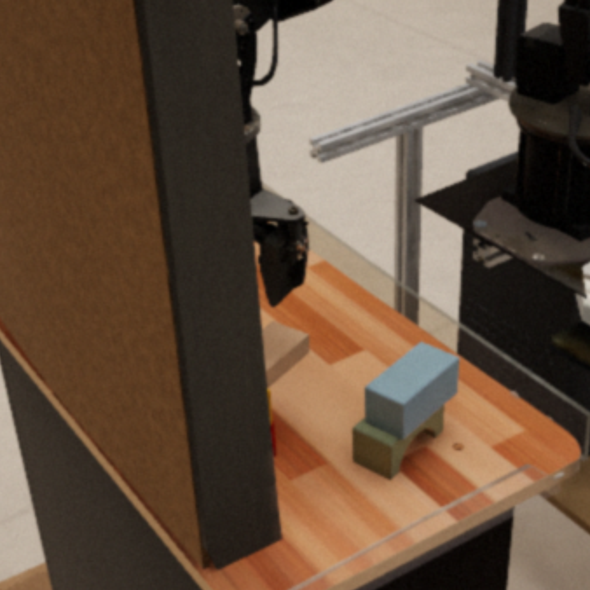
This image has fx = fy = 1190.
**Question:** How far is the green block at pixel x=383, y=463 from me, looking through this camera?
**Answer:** Approx. 73.9 centimeters

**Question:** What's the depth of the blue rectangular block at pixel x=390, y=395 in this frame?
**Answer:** Approx. 72.1 centimeters

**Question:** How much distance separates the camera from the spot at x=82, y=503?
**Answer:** Approx. 87.7 centimeters

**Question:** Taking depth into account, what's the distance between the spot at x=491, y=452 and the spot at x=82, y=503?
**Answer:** Approx. 31.1 centimeters

